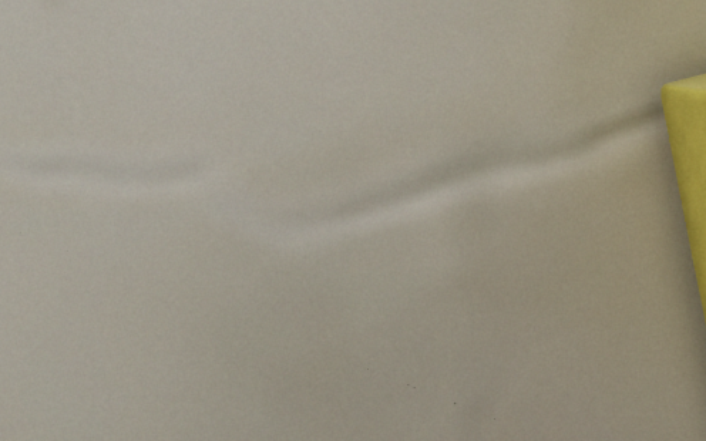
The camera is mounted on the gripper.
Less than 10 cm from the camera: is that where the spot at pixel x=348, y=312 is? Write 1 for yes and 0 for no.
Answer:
0
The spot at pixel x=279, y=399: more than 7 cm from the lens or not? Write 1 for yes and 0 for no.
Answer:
1
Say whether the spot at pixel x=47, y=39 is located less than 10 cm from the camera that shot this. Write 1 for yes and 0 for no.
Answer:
0
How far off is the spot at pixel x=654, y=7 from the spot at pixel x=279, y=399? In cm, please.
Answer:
9.3 cm
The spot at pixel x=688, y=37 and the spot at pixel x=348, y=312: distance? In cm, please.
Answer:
7.4 cm
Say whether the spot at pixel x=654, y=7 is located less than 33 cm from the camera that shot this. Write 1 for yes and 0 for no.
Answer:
1
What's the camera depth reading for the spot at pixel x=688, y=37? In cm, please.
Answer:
17.5 cm
